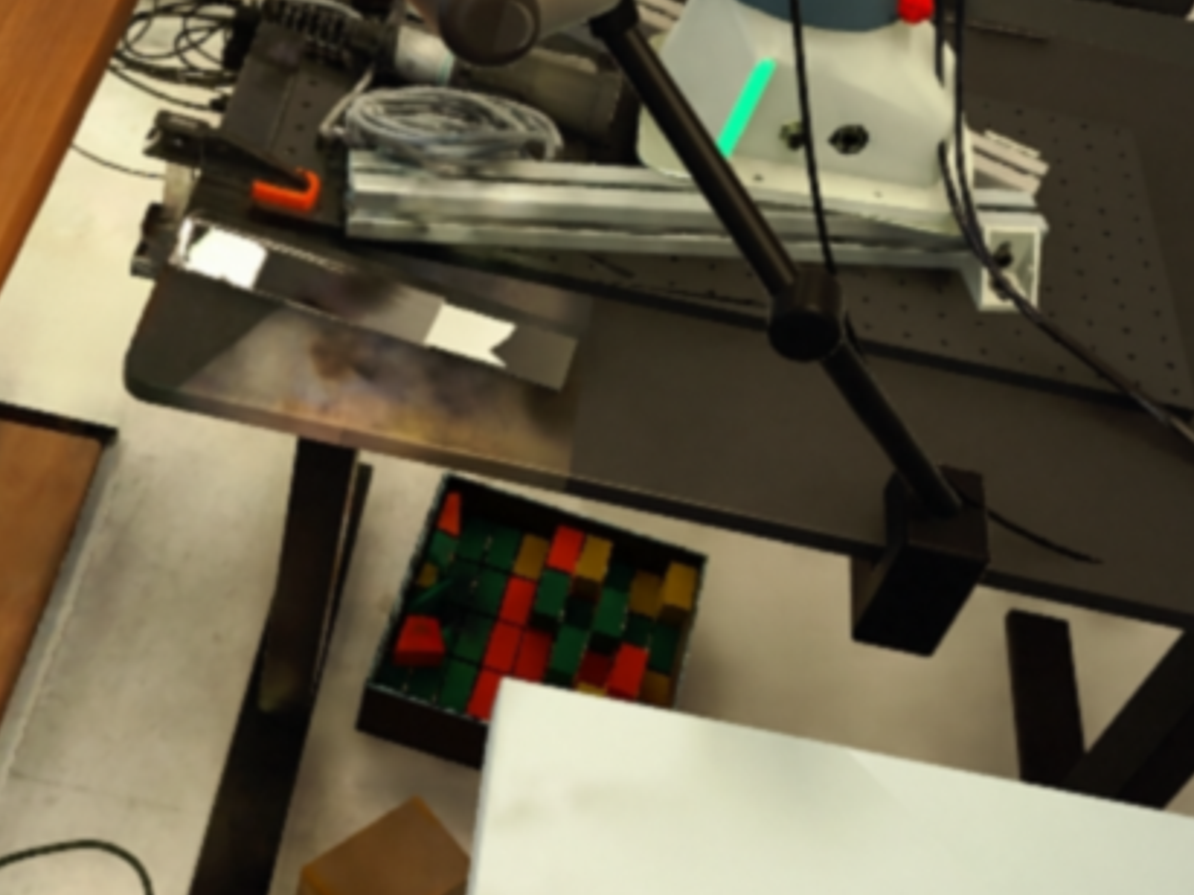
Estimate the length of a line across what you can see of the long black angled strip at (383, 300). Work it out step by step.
True size ≈ 24.5 cm
Edge pixels: (180, 234), (568, 360)
Size in the image = √((568 - 180)² + (360 - 234)²) = 408 px
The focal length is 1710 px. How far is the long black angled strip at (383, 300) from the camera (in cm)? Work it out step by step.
Distance from the camera = focal length · true size / size in the image = 1710 · 24.5 / 408 = 102.7 cm
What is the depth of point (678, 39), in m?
1.085
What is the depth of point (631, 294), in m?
1.068
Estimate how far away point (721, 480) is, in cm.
98.4
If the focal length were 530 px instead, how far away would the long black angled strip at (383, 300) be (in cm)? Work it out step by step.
Distance from the camera = focal length · true size / size in the image = 530 · 24.5 / 408 = 31.8 cm
